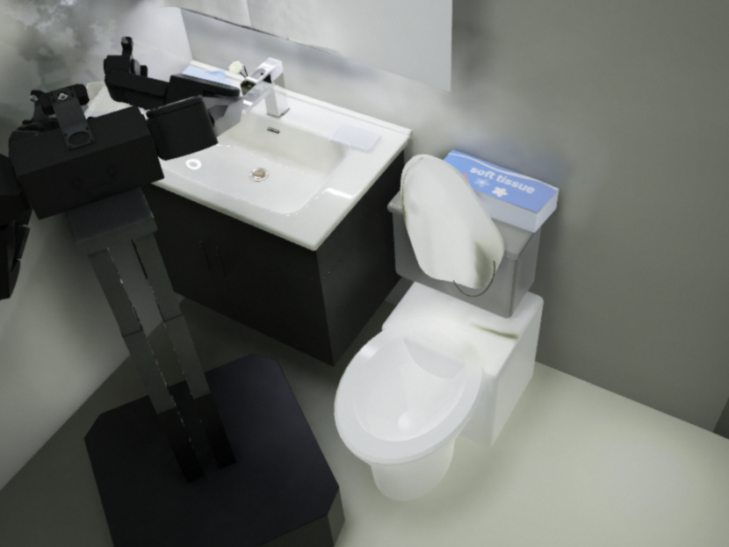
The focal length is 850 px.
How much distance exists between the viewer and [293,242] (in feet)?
7.352

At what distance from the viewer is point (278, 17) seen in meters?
2.199

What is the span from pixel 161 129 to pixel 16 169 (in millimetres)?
283

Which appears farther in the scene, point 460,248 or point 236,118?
point 460,248

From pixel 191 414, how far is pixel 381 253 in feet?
2.442

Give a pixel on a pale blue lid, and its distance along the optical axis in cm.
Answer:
(347, 133), 243.4 cm

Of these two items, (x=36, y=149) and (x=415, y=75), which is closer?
(x=36, y=149)

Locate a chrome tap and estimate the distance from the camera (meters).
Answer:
(275,100), 2.461 meters

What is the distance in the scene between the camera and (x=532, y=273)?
98.14 inches

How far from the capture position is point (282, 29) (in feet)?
7.291

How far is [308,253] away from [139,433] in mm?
777

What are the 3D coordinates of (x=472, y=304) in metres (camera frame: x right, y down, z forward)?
(0.320, 0.091, 2.497)

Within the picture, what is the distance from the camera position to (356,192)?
89.55 inches

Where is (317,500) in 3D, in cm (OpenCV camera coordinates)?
(-12.8, 62.0, 232.0)

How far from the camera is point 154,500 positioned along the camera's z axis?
235.3cm

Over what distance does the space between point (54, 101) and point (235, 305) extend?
3.566 ft

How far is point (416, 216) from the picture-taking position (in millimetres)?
2327

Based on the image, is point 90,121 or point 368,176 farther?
point 368,176

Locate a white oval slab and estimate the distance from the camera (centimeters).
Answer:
(437, 239), 233.2 centimeters

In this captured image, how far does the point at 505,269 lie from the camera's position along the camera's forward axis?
2313 millimetres
